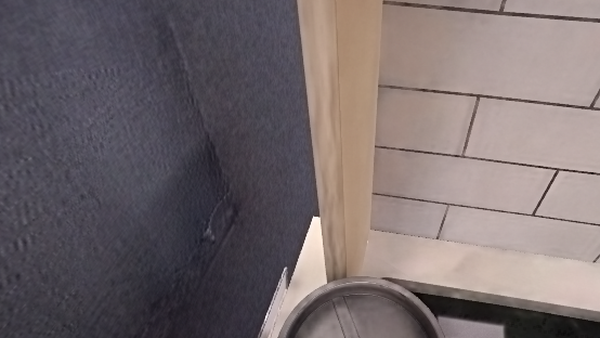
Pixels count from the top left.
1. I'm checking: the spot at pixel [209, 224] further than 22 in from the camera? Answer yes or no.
No.
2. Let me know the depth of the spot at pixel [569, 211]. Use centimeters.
Approximately 18.2 cm.
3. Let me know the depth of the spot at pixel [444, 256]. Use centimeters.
Approximately 22.0 cm.
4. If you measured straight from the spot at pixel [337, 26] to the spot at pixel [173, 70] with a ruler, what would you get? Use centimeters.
Approximately 29.5 cm.
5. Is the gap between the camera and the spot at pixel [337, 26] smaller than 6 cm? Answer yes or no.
No.
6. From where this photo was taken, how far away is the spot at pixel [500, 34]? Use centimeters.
Approximately 13.7 cm.
